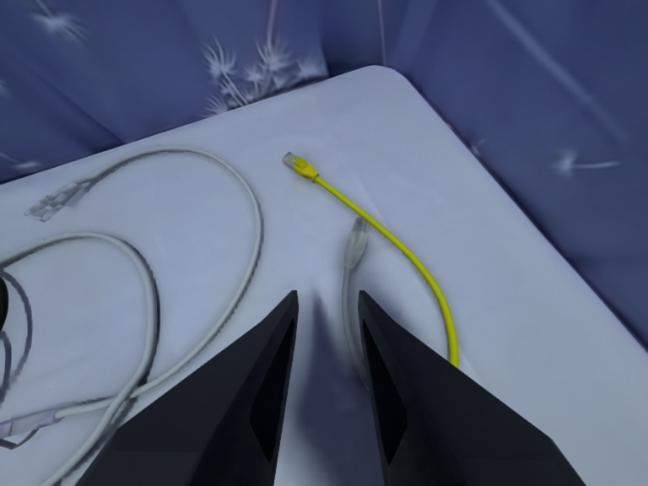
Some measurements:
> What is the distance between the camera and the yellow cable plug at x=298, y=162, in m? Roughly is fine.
0.17 m
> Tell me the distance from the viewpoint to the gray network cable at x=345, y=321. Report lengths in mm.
135 mm
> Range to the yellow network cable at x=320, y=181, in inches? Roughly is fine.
7 in
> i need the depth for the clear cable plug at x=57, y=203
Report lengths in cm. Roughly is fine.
17 cm
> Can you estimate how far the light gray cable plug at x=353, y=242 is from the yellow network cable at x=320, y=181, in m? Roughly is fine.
0.07 m
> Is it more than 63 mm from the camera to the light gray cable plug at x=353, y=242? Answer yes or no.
yes
